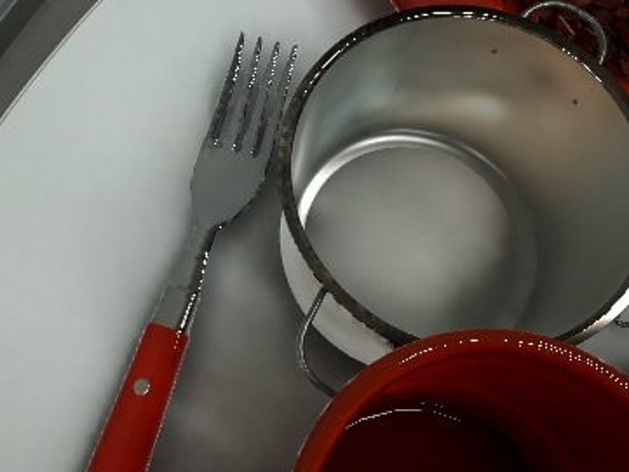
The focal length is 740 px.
Prompt: What distance is the silver metal container at pixel [565, 202] from the camera at?
Response: Approximately 9 in

Prompt: What distance is the surface at [161, 98] from the camera at?
Response: Approximately 10 in

Prompt: What distance is the surface at [490, 415] from the camera at?
Response: Approximately 9 in

Prompt: What distance is the surface at [124, 47] from the camera at?
Response: Approximately 10 in

Prompt: What distance is the surface at [208, 72] from the camera at?
Response: Approximately 10 in

Prompt: What distance is the surface at [101, 225] from the camera at?
Response: Approximately 10 in

Prompt: How far is the silver metal container at pixel [565, 202] from the surface at [124, 47]?
Response: Approximately 6 in

